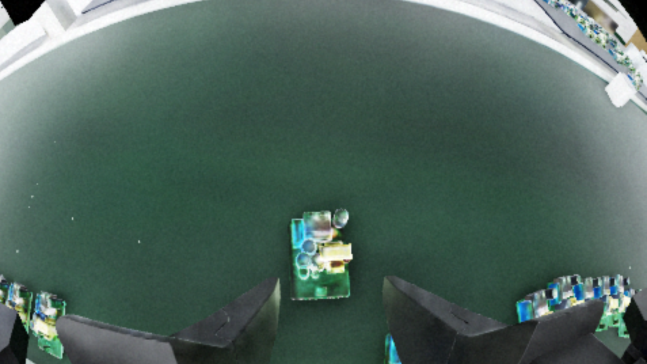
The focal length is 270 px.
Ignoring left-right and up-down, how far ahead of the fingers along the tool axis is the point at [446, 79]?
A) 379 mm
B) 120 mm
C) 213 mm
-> B) 120 mm
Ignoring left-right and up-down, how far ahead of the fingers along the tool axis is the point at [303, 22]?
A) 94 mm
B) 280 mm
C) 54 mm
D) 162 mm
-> D) 162 mm
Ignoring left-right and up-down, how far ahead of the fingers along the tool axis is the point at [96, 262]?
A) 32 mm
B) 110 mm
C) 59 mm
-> A) 32 mm
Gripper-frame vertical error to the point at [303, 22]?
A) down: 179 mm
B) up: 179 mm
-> B) up: 179 mm
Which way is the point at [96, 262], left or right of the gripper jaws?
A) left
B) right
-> A) left
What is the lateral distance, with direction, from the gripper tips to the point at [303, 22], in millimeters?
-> Left: 14 mm
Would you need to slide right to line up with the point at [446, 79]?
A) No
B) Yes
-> B) Yes
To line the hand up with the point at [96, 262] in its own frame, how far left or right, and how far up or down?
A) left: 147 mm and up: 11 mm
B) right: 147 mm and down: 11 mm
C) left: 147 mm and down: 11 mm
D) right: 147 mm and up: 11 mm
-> C) left: 147 mm and down: 11 mm
